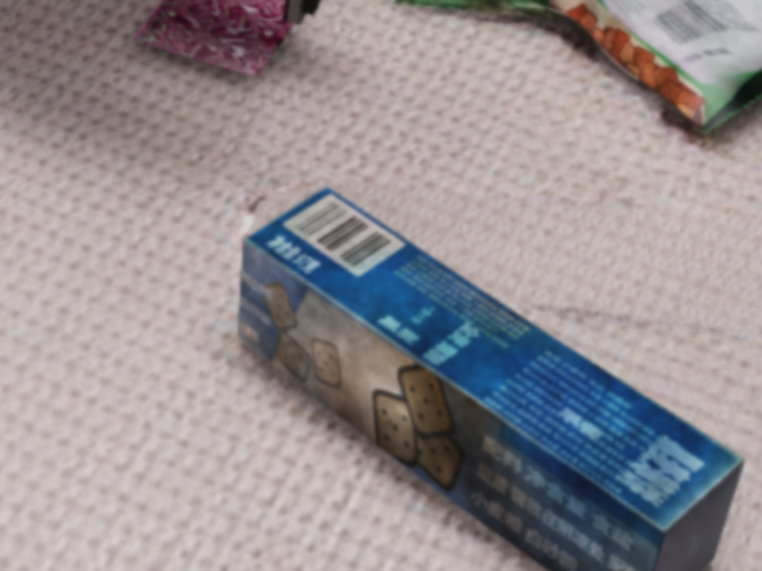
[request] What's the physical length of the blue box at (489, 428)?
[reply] 20 cm
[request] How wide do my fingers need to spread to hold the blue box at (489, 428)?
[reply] 7 cm
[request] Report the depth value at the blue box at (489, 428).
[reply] 86 cm
